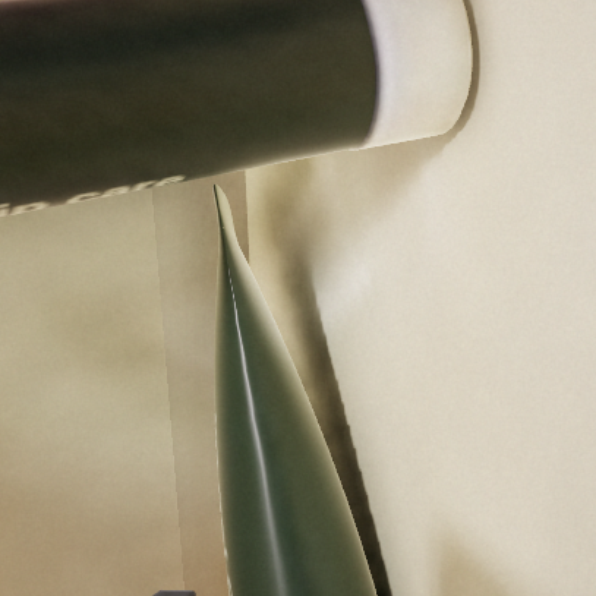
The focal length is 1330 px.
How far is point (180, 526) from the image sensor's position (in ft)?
0.609

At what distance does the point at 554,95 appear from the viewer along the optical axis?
9.3 cm

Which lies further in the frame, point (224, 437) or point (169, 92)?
point (224, 437)

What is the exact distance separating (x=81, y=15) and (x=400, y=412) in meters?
0.056

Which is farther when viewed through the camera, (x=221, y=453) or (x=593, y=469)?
(x=221, y=453)

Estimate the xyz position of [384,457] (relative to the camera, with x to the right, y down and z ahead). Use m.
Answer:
(0.009, 0.017, 0.139)

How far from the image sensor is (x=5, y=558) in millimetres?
177

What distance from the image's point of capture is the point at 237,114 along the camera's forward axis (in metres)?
0.096

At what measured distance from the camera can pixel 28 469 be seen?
172 mm

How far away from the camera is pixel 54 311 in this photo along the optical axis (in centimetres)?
16.4

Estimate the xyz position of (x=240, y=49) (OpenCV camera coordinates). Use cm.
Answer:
(-0.4, -1.8, 9.5)

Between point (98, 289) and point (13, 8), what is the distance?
7.5 centimetres

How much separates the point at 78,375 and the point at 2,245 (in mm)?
21

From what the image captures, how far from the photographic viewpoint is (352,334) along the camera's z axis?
0.141 meters

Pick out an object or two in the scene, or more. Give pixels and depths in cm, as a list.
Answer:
- lip balm stick (76, 98): 9.1 cm

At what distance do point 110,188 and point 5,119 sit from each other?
0.034 feet

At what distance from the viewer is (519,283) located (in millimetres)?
104
